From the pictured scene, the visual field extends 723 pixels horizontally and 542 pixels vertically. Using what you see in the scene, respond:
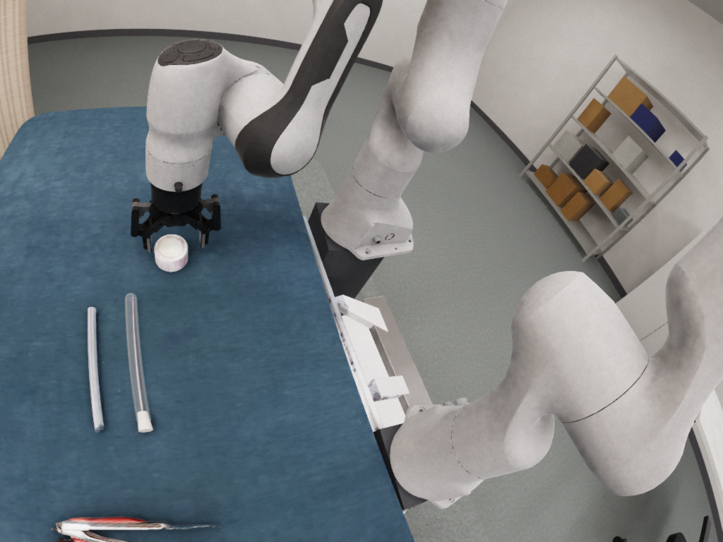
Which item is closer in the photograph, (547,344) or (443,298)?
(547,344)

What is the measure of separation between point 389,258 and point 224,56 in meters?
1.600

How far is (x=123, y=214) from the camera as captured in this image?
0.541 meters

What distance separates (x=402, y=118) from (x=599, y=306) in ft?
1.188

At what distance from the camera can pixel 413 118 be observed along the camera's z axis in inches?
17.50

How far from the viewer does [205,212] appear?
62.5 centimetres

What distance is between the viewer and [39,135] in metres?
0.540

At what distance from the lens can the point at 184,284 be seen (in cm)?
52.1

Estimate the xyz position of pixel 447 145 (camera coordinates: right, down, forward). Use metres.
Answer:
(0.125, -0.182, 0.470)

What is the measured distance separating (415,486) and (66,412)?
518mm

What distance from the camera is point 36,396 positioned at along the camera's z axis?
1.017 feet

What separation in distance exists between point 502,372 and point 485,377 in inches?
5.57

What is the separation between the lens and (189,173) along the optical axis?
1.236 ft

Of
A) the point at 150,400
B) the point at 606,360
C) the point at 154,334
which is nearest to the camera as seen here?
the point at 606,360

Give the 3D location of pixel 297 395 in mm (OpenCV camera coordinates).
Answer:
(-96, 188, 494)

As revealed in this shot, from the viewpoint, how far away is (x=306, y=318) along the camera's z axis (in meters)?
0.581

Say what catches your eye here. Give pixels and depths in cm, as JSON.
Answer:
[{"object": "white round lid", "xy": [167, 259], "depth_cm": 49.9}, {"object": "clear tube", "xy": [143, 413], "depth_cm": 36.4}]

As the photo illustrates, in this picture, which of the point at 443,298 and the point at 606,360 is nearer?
the point at 606,360
